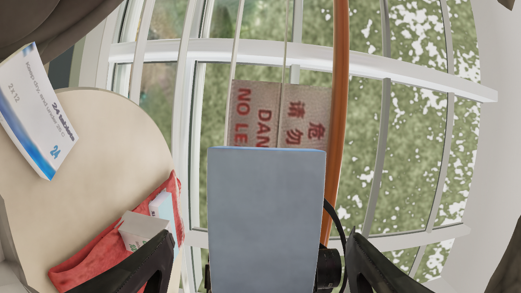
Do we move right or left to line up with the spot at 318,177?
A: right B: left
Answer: A
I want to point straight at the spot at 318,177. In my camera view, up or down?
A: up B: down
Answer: A
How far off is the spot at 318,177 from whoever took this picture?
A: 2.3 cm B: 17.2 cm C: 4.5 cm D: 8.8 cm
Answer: D
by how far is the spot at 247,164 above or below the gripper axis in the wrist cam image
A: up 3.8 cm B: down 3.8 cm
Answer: A
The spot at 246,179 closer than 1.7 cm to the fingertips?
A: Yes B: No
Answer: B
